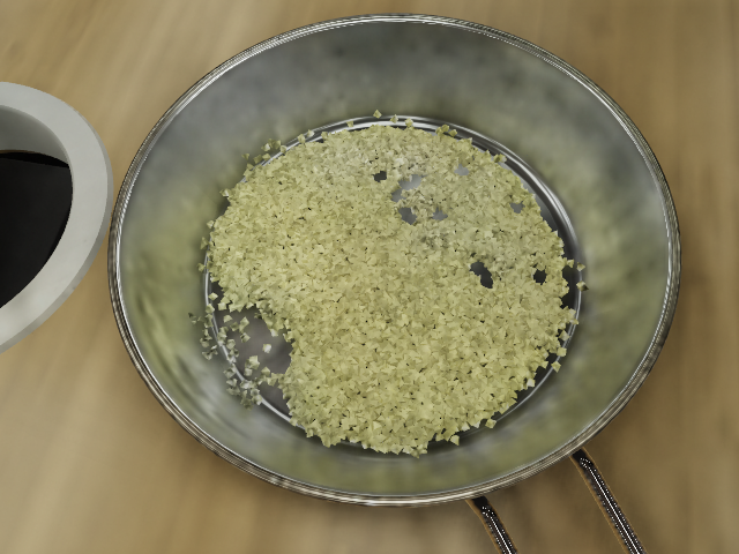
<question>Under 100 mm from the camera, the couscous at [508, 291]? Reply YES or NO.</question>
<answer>NO.</answer>
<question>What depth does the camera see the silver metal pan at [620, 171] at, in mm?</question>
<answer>155 mm.</answer>
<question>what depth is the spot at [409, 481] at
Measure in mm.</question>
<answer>125 mm.</answer>
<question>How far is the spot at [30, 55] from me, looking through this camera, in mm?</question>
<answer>205 mm.</answer>
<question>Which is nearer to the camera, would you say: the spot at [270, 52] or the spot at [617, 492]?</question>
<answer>The spot at [617, 492].</answer>
